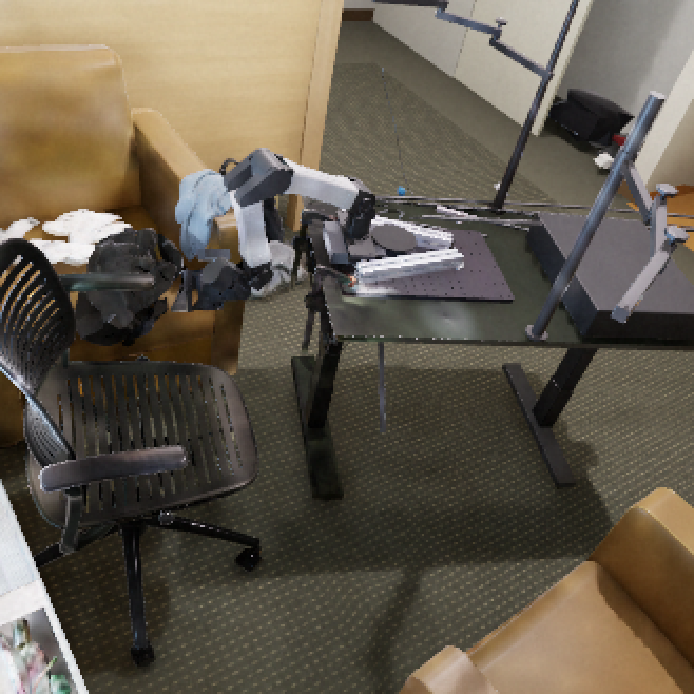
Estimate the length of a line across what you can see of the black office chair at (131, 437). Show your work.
Physical size ≈ 50.6 cm
Edges: (25, 466), (246, 406)
Apparent size = √((246 - 25)² + (466 - 406)²) = 229 px
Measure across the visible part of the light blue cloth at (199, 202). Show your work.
Physical size ≈ 20.4 cm
Edges: (181, 234), (218, 173)
Apparent size = √((218 - 181)² + (234 - 173)²) = 71 px
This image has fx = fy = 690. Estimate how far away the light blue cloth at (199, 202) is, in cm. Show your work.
Depth = focal length × physical size / apparent size = 690 × 20.4 / 71 = 198.3 cm
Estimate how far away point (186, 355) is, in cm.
211.0
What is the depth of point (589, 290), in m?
1.743
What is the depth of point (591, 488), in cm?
240.9
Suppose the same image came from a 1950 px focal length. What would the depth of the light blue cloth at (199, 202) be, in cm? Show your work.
Depth = focal length × physical size / apparent size = 1950 × 20.4 / 71 = 560.3 cm
